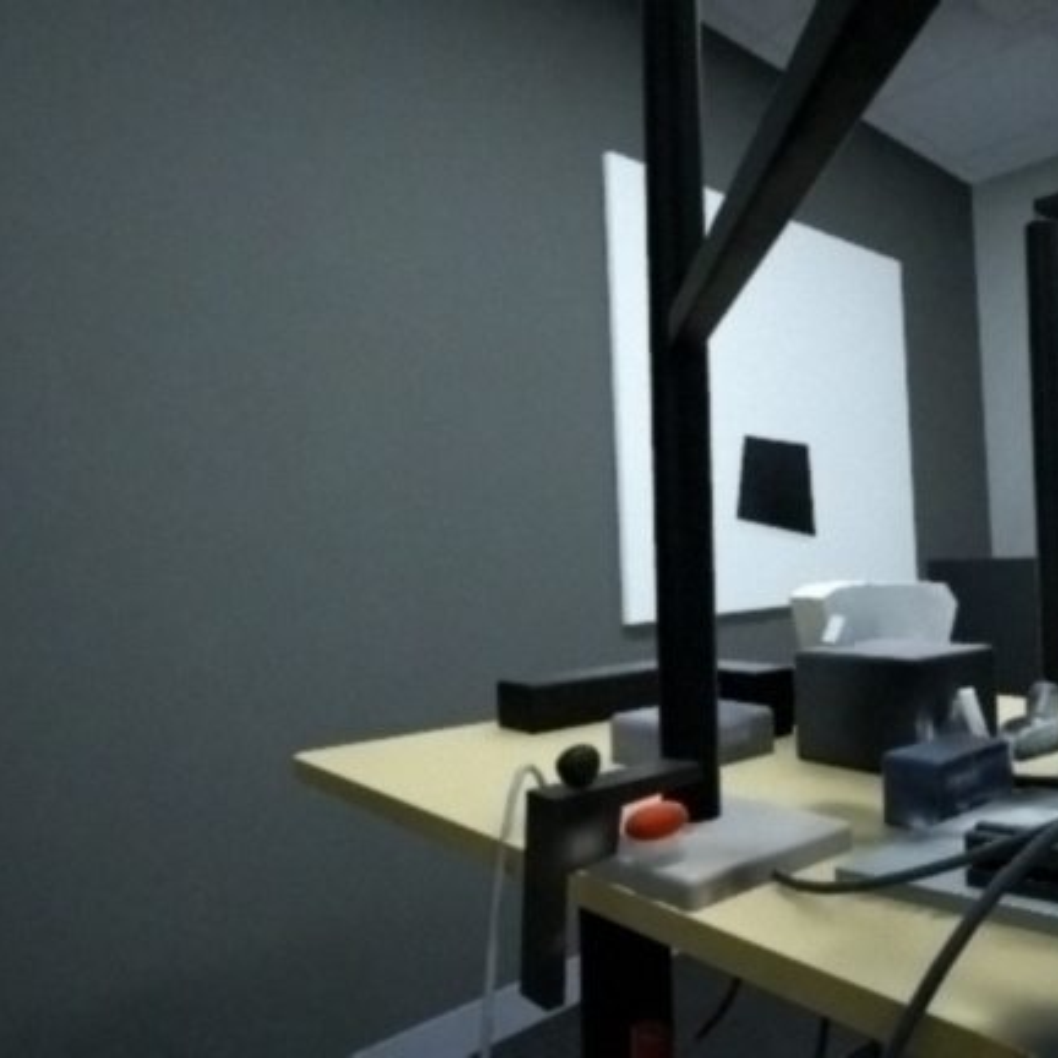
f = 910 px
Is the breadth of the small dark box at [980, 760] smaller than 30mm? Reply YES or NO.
NO

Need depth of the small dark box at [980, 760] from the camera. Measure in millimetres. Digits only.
548

